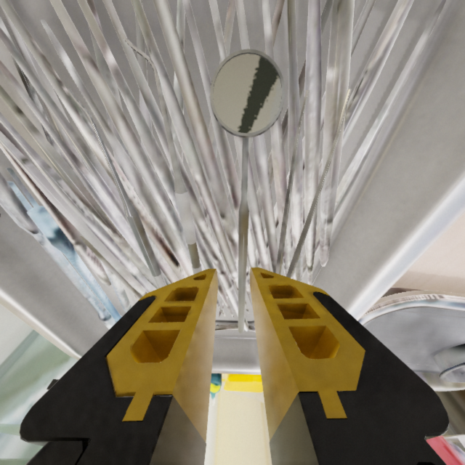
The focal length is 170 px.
For this frame, decide whether the end effector is aligned with point (213, 205) to within 0.02 meters.
Answer: No
For this image, determine the depth of point (213, 205).
Answer: I'd say 0.08 meters.
Which is nearer the gripper: point (379, 153), or point (78, 295)?
Answer: That's point (379, 153).
